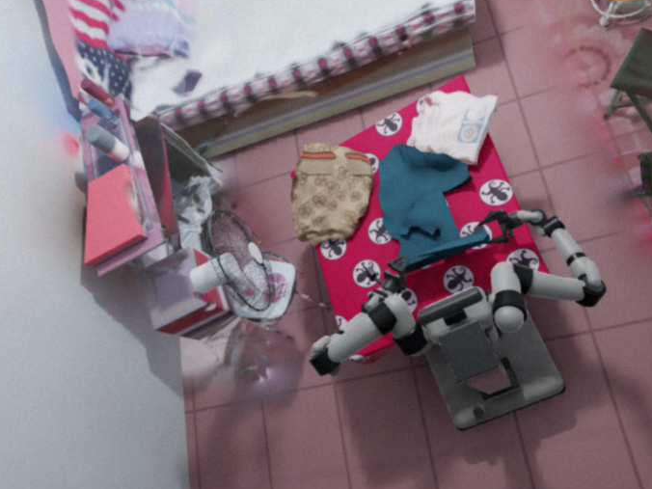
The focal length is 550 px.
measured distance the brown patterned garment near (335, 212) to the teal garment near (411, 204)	0.32 meters
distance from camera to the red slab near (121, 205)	2.42 meters
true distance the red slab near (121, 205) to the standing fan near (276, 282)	0.75 meters
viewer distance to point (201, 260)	2.68 meters
